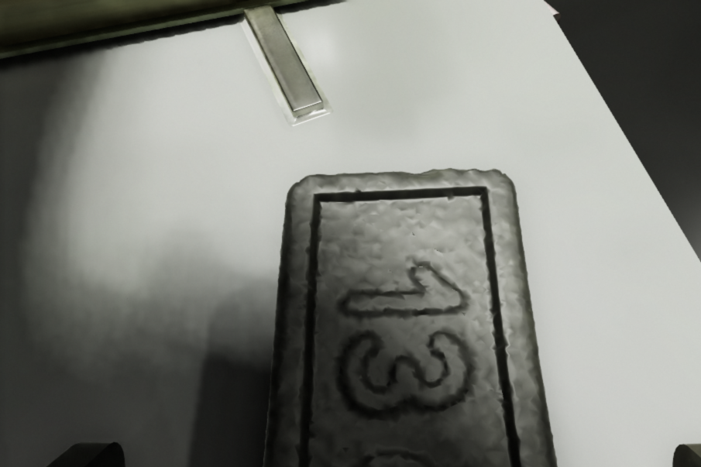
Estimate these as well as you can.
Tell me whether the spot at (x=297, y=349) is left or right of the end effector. Easy: left.
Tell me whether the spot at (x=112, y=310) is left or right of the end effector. Easy: left.
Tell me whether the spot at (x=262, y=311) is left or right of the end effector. Easy: left.
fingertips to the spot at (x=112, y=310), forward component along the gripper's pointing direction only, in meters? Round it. Around 0.04 m forward.
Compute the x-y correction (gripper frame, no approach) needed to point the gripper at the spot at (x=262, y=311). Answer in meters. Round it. The gripper should go 0.03 m left and 0.02 m up.
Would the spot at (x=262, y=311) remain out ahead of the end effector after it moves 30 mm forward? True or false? True.
